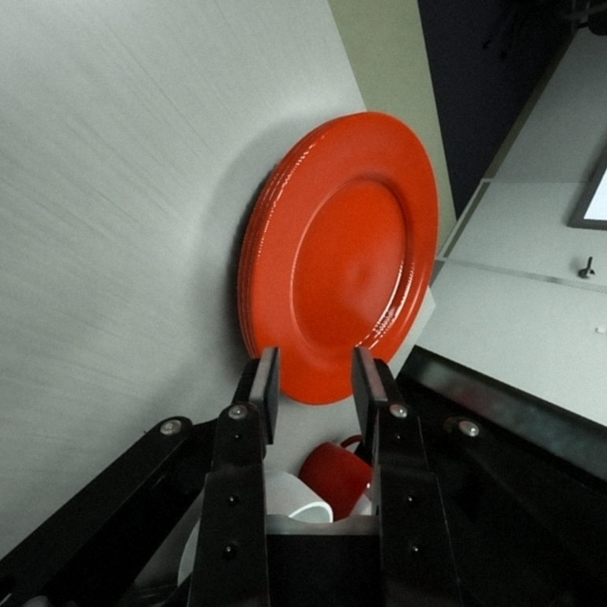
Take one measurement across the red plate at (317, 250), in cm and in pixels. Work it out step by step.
Real span ≈ 24.2 cm
Edges: (295, 400), (390, 115)
Span in the image = √((390 − 295)² + (400 − 115)²) = 300 px
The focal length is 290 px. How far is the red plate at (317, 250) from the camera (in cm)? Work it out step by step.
Depth = focal length × real span ÷ span in the image = 290 × 24.2 ÷ 300 = 23.4 cm
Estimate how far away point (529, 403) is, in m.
0.408
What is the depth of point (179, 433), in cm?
8.1
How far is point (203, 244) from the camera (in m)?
0.185
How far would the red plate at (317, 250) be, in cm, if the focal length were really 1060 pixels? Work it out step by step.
Depth = focal length × real span ÷ span in the image = 1060 × 24.2 ÷ 300 = 85.5 cm
